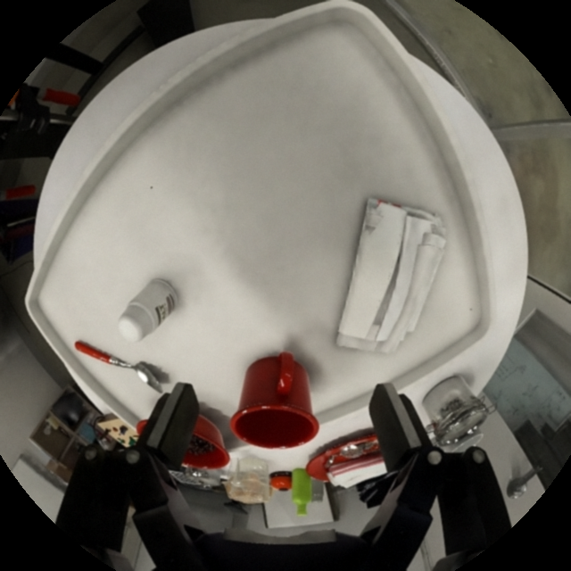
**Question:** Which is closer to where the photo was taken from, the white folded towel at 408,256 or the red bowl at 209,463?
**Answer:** The closer one is the white folded towel.

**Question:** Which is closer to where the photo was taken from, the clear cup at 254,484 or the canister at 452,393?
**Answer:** The closer one is the canister.

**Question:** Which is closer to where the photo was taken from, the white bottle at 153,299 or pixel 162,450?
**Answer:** The closer one is pixel 162,450.

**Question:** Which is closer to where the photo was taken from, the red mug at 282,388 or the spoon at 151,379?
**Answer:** The closer one is the red mug.

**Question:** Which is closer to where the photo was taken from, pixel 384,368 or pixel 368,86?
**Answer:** The closer one is pixel 368,86.

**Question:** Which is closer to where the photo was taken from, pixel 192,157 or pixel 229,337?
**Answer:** The closer one is pixel 192,157.

